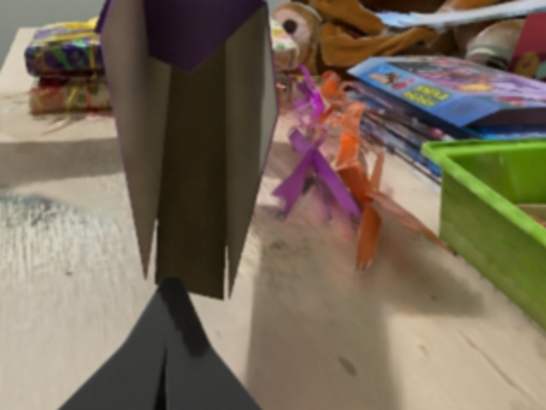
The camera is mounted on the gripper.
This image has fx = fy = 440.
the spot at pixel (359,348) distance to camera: 26 centimeters
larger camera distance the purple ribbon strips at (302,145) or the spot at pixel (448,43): the spot at pixel (448,43)
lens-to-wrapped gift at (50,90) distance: 44 centimeters
